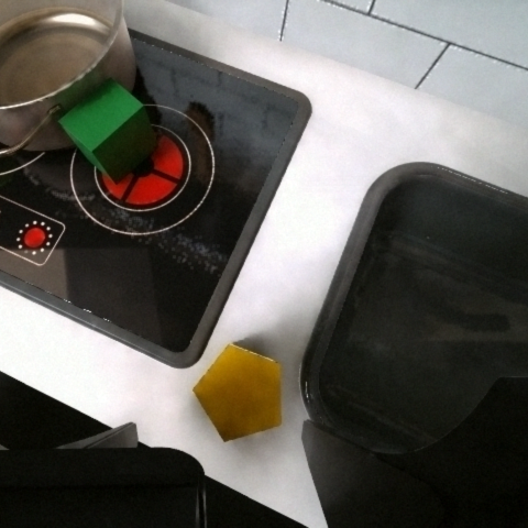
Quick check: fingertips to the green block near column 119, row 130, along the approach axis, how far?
8.3 centimeters
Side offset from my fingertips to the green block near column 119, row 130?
left: 5.2 centimeters
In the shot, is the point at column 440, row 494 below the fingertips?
yes
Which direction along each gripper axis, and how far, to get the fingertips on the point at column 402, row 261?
right: 14.4 centimeters / up: 2.5 centimeters / forward: 12.8 centimeters
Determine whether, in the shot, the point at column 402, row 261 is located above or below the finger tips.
above
